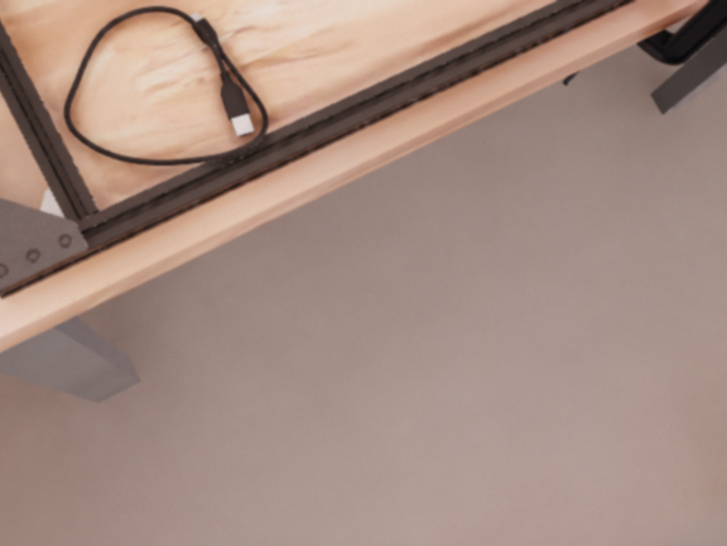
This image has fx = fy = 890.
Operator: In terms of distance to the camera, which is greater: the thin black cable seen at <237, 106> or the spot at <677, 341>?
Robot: The spot at <677, 341>.
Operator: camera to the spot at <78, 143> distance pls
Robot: 58 cm.
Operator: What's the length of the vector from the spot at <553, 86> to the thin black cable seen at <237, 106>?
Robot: 108 cm.
